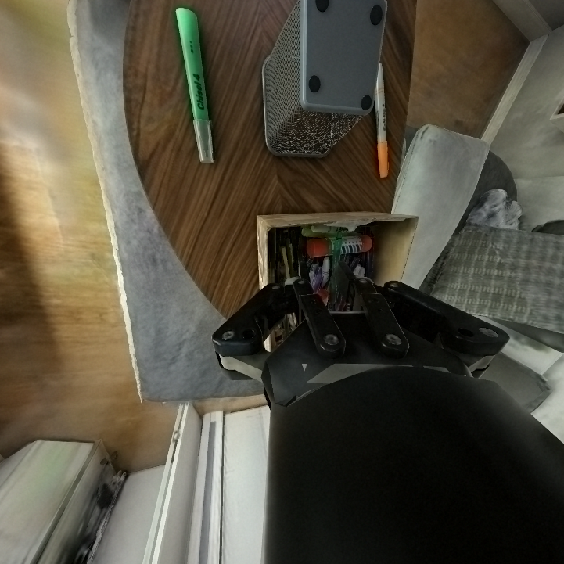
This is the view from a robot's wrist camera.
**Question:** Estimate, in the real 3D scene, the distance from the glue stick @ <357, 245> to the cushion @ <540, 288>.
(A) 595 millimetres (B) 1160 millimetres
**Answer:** B

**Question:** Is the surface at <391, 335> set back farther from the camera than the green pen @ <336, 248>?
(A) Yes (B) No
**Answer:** B

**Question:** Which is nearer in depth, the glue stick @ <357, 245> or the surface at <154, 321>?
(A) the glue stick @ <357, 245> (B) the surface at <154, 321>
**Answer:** A

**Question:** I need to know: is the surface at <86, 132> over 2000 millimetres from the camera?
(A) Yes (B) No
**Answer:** B

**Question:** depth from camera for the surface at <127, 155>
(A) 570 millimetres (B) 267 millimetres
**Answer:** A

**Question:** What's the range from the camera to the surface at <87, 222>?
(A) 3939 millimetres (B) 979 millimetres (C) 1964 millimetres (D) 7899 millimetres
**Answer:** B

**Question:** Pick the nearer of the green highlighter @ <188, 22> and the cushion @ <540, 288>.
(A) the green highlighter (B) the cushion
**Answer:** A

